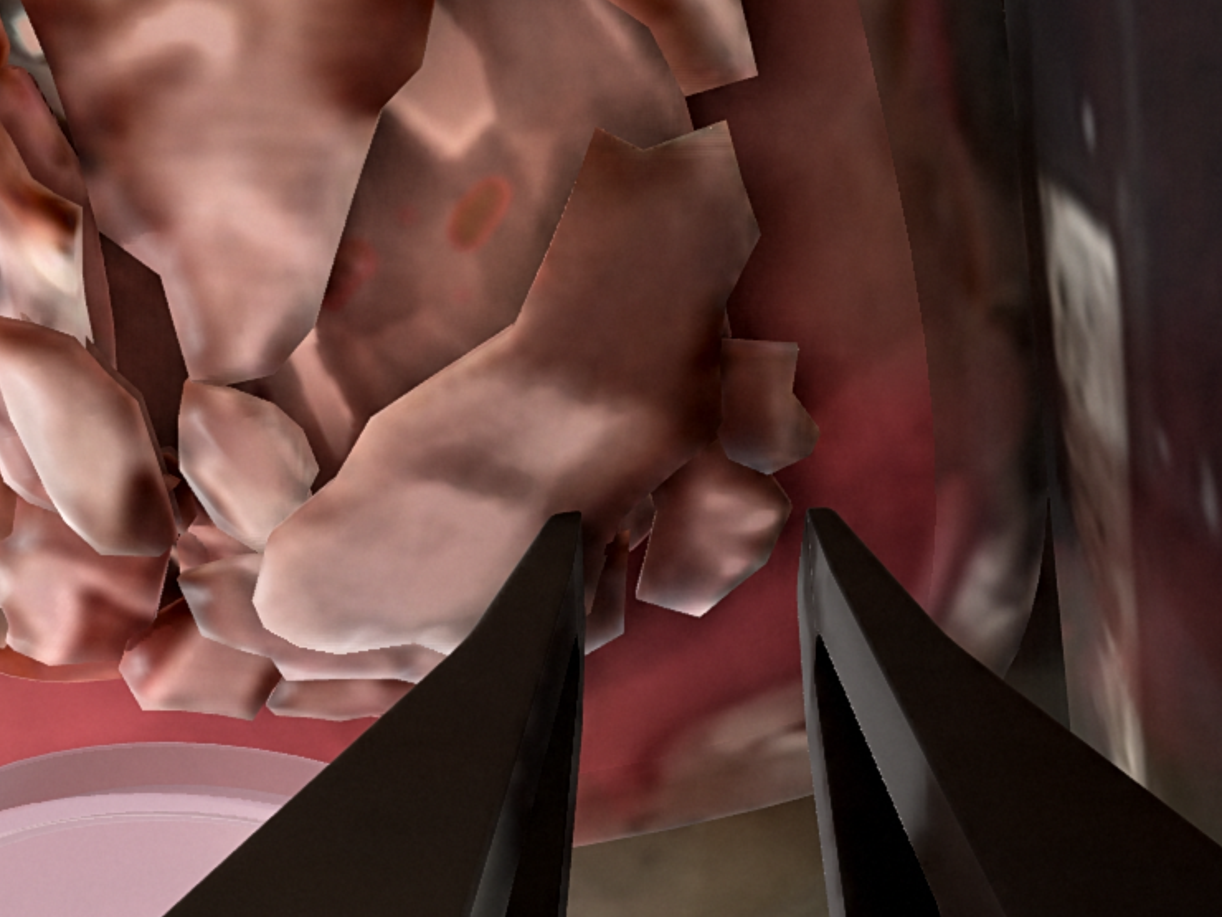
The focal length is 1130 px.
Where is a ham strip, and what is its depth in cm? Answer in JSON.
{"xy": [76, 400], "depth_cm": 11.8}
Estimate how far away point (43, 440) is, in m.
0.122
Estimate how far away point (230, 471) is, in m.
0.121
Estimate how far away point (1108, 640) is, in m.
0.129
